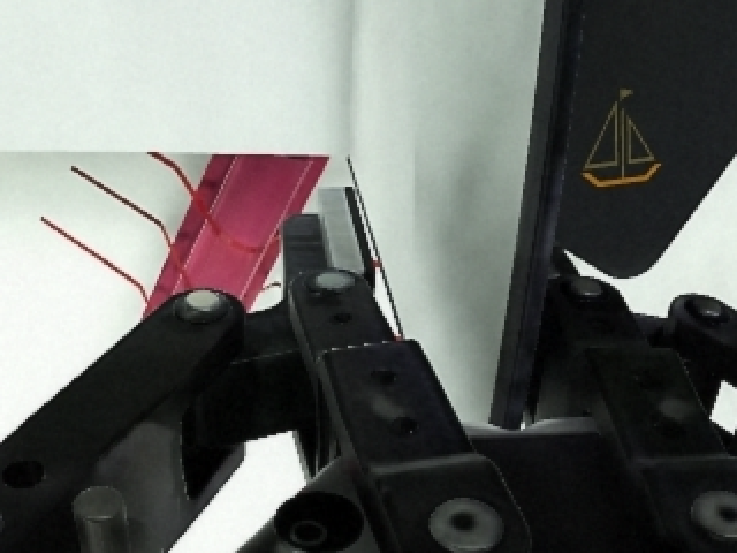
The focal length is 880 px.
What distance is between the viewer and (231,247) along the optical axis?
1.141 ft

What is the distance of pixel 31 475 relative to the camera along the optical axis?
0.289ft

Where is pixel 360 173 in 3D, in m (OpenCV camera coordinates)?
(-0.002, -0.031, 0.269)

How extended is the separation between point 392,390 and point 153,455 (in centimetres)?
3.0

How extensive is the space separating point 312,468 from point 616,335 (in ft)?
0.151

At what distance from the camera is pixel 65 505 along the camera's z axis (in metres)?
0.083

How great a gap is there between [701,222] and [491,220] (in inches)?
12.06

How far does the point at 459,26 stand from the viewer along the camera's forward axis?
0.452 feet

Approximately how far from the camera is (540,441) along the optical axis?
9.9 centimetres

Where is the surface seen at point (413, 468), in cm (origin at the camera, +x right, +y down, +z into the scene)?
(0.4, 1.8, 8.1)

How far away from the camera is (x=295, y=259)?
0.143m

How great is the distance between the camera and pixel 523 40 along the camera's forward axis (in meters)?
0.105

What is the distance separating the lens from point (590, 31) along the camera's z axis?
0.346 m

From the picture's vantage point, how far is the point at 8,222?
0.364 m

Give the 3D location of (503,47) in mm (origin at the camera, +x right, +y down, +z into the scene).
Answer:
(18, -30, 114)
